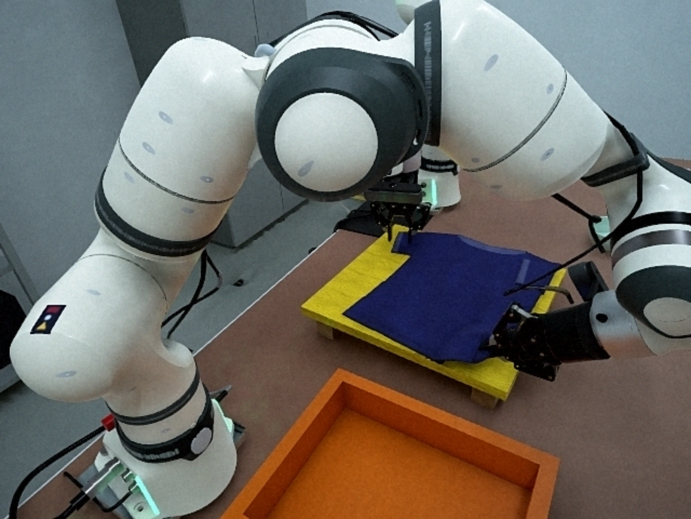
Input: depth check: the board at [378, 260] beyond point [45, 14]? Yes or no?
Output: No.
Input: Which one is less deep in the scene, point [40, 441] or point [501, 293]?
Output: Point [501, 293].
Input: Point [118, 221] vs point [644, 460]: is the first one farther from the camera? Yes or no?
Output: No.
Input: What distance separates point [85, 205] from the camera?
Output: 226.0 centimetres.
Input: How far does point [41, 322] lie from the point of view of this shot?
Output: 40.0 centimetres.
